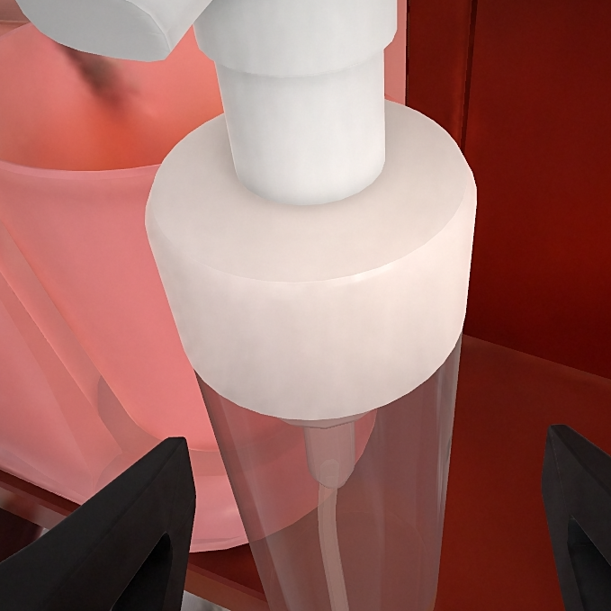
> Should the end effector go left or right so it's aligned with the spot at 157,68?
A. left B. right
A.
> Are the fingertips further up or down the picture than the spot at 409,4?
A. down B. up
A.
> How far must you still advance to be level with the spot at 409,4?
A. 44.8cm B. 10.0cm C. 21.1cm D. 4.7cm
B.
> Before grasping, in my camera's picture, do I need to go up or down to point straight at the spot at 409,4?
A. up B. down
A.
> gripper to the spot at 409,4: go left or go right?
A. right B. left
A.
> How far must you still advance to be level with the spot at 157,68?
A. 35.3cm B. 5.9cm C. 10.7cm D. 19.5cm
C.
